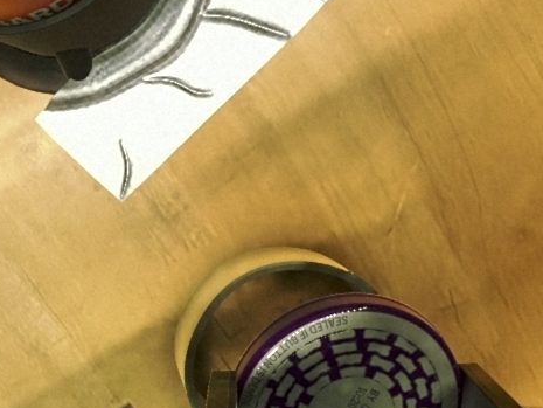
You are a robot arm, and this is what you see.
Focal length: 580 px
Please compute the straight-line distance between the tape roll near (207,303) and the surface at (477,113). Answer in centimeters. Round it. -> 13 centimeters
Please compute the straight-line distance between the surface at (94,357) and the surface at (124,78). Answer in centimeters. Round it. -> 11 centimeters
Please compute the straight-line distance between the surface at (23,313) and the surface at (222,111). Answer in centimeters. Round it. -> 11 centimeters
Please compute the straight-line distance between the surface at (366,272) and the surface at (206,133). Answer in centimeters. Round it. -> 8 centimeters
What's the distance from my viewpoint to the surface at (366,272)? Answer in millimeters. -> 233 millimeters
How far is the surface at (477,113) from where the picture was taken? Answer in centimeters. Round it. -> 23 centimeters
